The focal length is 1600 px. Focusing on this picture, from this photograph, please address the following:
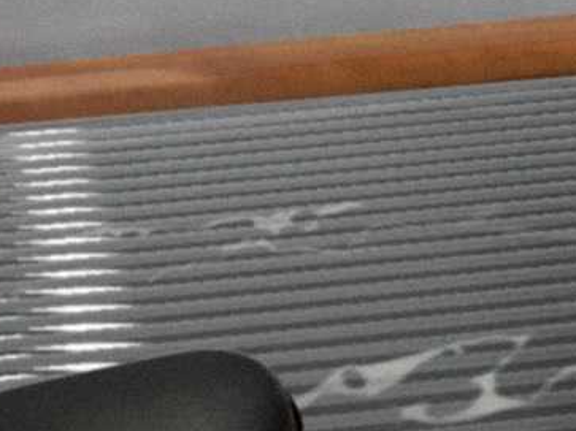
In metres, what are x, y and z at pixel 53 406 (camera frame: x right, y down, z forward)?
(-0.030, 0.024, 0.202)

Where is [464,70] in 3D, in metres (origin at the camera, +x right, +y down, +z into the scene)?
(0.043, -0.036, 0.399)

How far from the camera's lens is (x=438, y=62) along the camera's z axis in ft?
1.302

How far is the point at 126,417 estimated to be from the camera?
0.198m

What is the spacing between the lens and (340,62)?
393 millimetres

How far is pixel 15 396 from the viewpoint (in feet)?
0.673

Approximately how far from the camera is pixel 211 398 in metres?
0.201

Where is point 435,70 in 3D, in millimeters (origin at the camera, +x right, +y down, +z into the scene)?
(36, -36, 398)

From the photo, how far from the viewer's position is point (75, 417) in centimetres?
19.9

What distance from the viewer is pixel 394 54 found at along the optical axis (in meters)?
0.396

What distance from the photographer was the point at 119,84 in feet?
1.256

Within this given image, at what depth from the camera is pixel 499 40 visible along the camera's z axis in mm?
403

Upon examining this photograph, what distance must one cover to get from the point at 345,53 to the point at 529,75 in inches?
1.82
